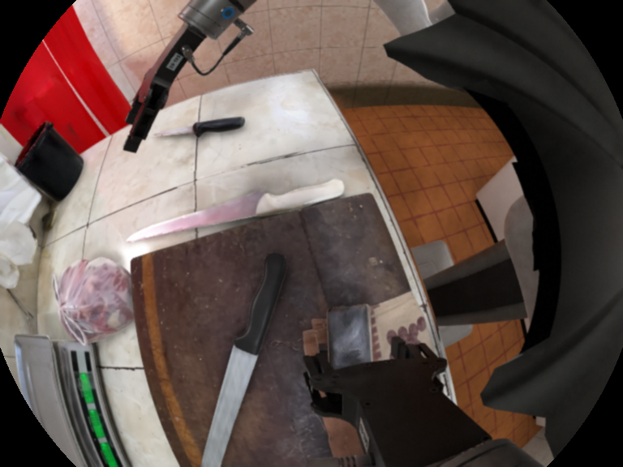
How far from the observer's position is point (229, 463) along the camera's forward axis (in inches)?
7.18

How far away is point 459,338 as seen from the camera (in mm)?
802

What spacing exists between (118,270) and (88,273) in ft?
0.189

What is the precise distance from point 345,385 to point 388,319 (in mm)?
178

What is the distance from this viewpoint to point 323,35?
1.082 m

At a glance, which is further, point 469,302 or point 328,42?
point 328,42

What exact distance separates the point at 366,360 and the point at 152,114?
0.351 meters

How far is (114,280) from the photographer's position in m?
0.263

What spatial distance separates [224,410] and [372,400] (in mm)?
235

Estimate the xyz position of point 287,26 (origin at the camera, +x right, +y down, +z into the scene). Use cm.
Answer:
(-14.5, -125.6, 97.7)

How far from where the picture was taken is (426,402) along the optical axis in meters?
0.077

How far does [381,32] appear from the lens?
109.5 cm

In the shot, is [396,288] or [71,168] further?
[71,168]

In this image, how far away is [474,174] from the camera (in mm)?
1533

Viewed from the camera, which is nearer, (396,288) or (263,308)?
(263,308)

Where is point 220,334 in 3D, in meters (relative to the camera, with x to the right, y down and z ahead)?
(-0.117, 0.129, 0.257)

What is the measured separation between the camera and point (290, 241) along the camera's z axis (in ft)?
1.003

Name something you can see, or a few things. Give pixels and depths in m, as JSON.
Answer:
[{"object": "silver bladed knife", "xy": [259, 312], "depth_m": 0.251}, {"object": "small knife", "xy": [206, 125], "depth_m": 0.419}, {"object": "long knife", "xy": [291, 199], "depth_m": 0.348}, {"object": "black bin", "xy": [68, 163], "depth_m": 0.354}]
